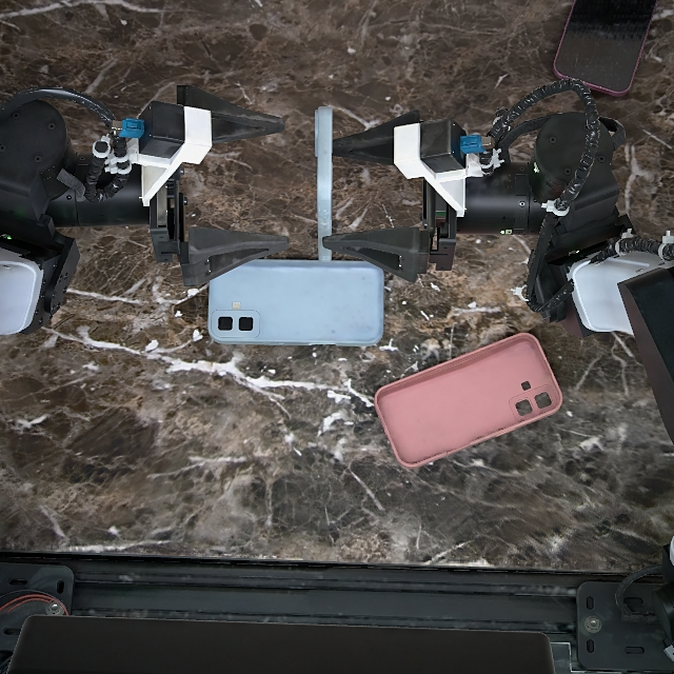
<question>What's the camera depth reading for the light blue phone case at x=320, y=150? No need to be exact. Tell me briefly.</question>
<answer>Looks like 1.3 meters.</answer>
<question>Kindly provide the distance between the light blue phone case at x=320, y=150 and the pink phone case at x=443, y=413. No need to be exact. Tell me briefly.</question>
<answer>Estimated: 0.3 meters.</answer>
<question>What's the distance between pixel x=26, y=210 and pixel x=385, y=473? No need to be exact. Tell me briefly.</question>
<answer>Estimated: 0.4 meters.</answer>
<question>Quick one: depth of pixel x=306, y=389? No need to be exact. Tell me briefly.</question>
<answer>Approximately 1.5 meters.</answer>
<question>Estimate the true distance between pixel x=145, y=50 and pixel x=513, y=526. No need to be exact. Tell me briefly.</question>
<answer>0.5 meters or so.</answer>
<question>Let me know the depth of the pink phone case at x=443, y=413. No need to be exact. Tell me briefly.</question>
<answer>1.5 meters from the camera.</answer>
